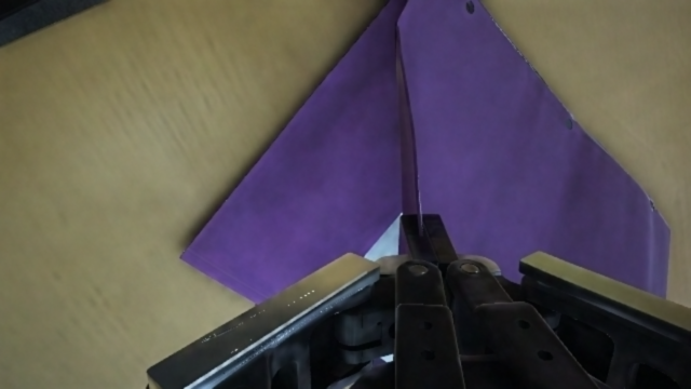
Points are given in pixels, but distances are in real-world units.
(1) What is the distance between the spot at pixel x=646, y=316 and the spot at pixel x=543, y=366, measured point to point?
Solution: Approx. 3.3 cm
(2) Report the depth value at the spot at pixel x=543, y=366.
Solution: Approx. 8.3 cm
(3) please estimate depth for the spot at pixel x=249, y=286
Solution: Approx. 30.5 cm
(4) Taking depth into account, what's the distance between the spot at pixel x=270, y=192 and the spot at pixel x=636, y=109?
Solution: Approx. 26.6 cm
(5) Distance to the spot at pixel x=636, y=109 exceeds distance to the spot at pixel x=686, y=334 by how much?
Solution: Approx. 23.7 cm
